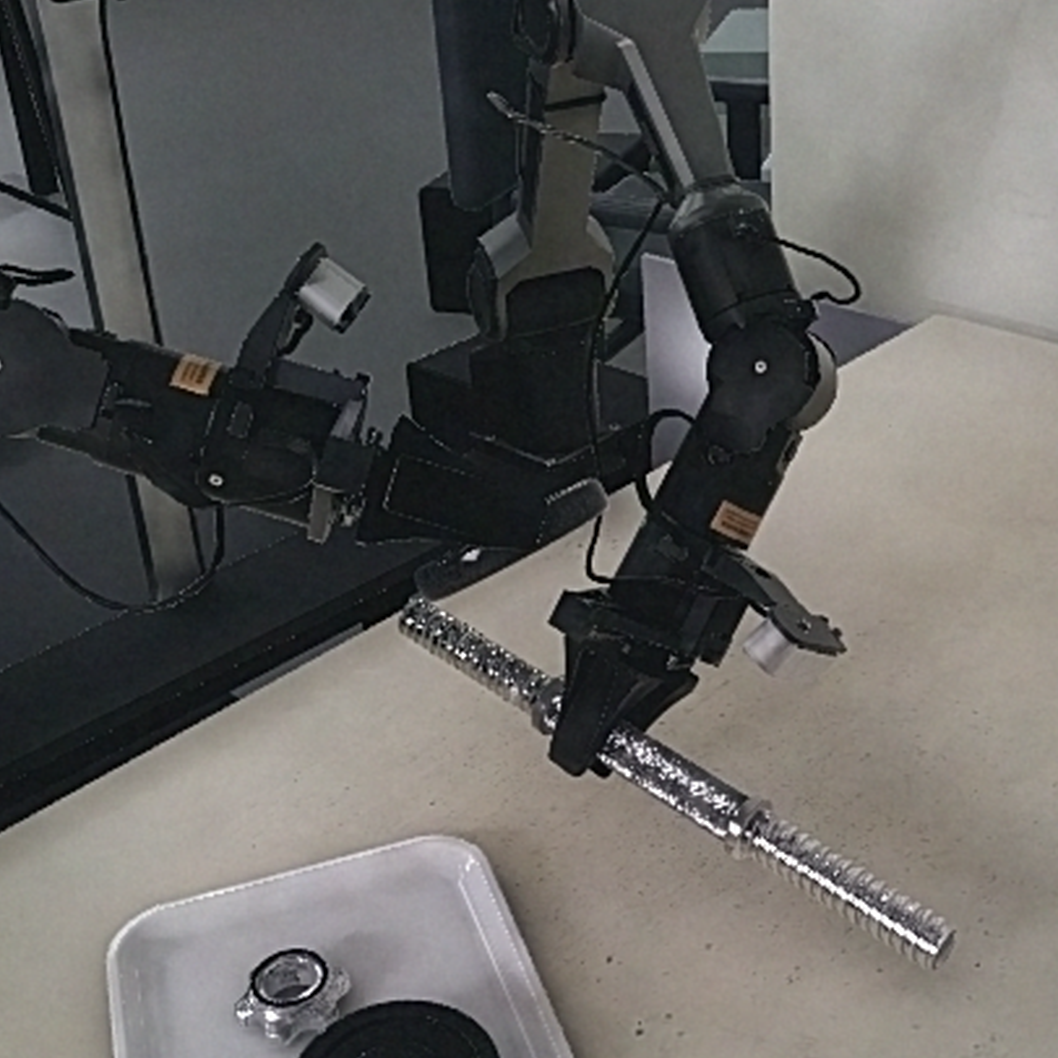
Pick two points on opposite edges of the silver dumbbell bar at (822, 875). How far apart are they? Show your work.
Real size ≈ 20.1 cm
Endpoints: (610, 735), (946, 958)
Size in the image = √((946 − 610)² + (958 − 735)²) = 403 px
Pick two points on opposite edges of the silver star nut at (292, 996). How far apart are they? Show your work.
Real size ≈ 4.7 cm
Endpoints: (265, 1040), (319, 954)
Size in the image = √((319 − 265)² + (1040 − 954)²) = 102 px
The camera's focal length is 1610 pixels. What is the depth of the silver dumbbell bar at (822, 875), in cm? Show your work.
Depth = focal length × real size / size in the image = 1610 × 20.1 / 403 = 80.3 cm
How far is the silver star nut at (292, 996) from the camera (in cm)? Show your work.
Depth = focal length × real size / size in the image = 1610 × 4.7 / 102 = 74.2 cm
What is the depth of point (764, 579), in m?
0.830
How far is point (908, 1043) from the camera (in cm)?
73.7
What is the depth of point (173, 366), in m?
0.685
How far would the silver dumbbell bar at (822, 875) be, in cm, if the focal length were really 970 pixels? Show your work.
Depth = focal length × real size / size in the image = 970 × 20.1 / 403 = 48.4 cm
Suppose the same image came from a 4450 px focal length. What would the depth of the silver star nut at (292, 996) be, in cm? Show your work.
Depth = focal length × real size / size in the image = 4450 × 4.7 / 102 = 205.0 cm
